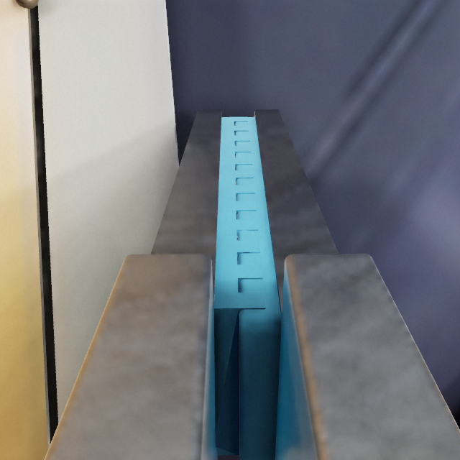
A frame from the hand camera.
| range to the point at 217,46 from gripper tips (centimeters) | 3.1 |
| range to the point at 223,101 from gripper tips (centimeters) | 2.3 |
